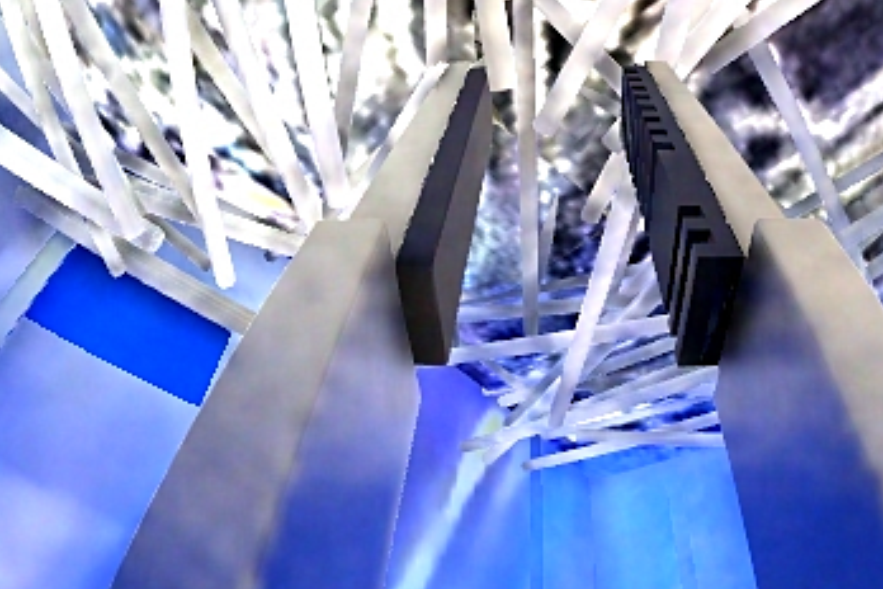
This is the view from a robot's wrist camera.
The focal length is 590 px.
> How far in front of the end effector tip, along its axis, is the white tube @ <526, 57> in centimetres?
1.9 cm
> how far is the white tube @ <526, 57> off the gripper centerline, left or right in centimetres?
0.6 cm left
